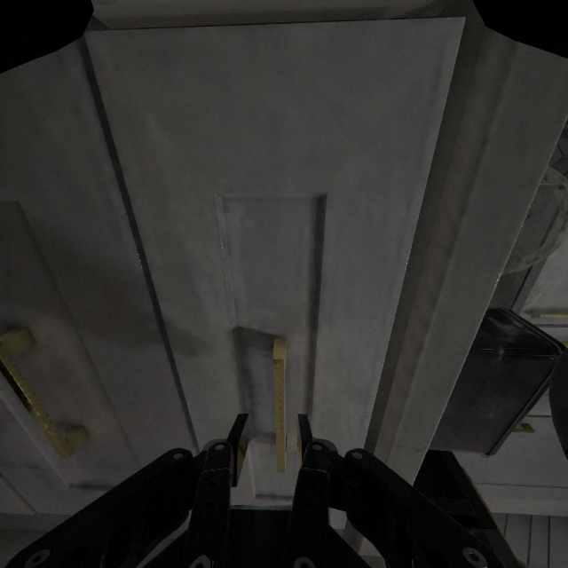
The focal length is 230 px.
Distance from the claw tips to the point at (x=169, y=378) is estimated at 11.4 centimetres.
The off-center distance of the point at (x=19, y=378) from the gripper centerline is 21.8 centimetres left.
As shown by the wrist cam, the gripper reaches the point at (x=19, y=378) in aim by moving up.
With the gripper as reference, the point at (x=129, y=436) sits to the left.
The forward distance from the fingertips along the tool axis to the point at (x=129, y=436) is 10.3 centimetres.
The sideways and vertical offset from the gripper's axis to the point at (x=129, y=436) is 16.4 centimetres left and 5.9 centimetres down.
